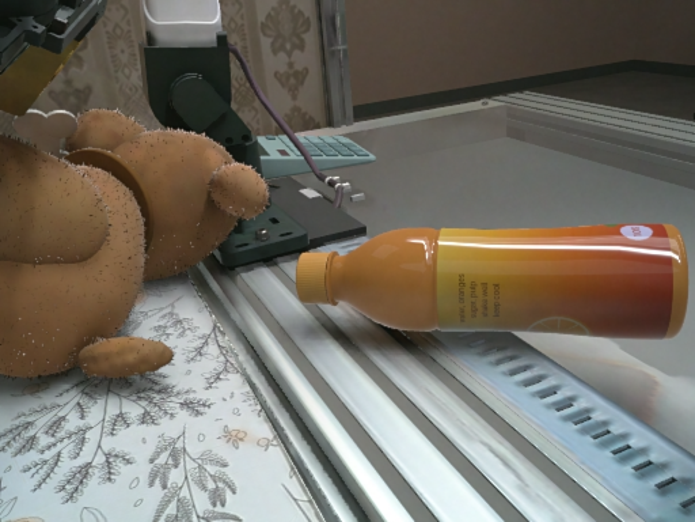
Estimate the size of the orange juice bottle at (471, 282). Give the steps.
Physical span ≈ 18.7 cm
Edges: (325, 282), (688, 282)
Span in pixels = 688 - 325 = 363 px
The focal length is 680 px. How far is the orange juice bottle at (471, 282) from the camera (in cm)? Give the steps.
Depth = focal length · physical span / span in pixels = 680 · 18.7 / 363 = 35.0 cm
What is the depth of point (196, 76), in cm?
50.0
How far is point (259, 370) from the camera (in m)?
0.401
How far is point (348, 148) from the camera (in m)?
0.769
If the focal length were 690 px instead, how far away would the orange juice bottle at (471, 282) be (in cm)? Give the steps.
Depth = focal length · physical span / span in pixels = 690 · 18.7 / 363 = 35.5 cm
